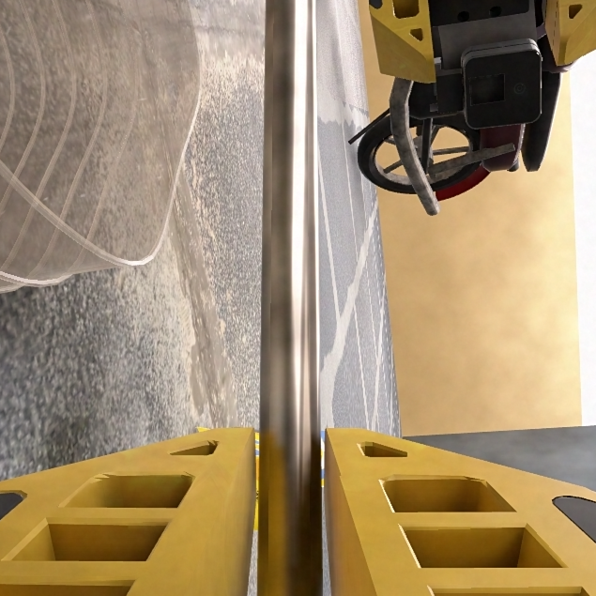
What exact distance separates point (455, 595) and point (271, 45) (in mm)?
90

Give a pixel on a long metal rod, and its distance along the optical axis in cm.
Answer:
[298,391], 9.4 cm

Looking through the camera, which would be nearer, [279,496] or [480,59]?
[279,496]

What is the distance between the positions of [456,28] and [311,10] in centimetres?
30.3

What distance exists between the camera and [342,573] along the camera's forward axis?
7.2cm

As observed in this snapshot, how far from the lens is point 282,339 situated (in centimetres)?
9.6

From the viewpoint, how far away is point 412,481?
7.3cm

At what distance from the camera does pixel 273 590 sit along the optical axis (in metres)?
0.087

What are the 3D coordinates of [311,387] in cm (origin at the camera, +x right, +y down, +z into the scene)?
(0.2, 1.2, 9.5)

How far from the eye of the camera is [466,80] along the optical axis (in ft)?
1.235

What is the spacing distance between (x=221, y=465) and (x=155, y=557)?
0.075 feet

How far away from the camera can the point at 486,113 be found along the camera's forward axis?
1.260ft

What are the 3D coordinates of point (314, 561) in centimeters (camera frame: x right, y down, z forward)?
(0.2, 3.4, 8.9)

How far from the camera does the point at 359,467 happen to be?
0.075 m

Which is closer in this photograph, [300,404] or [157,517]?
[157,517]

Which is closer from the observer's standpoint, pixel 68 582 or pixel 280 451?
pixel 68 582

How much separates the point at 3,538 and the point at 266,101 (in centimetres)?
7.6

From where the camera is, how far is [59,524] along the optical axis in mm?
61
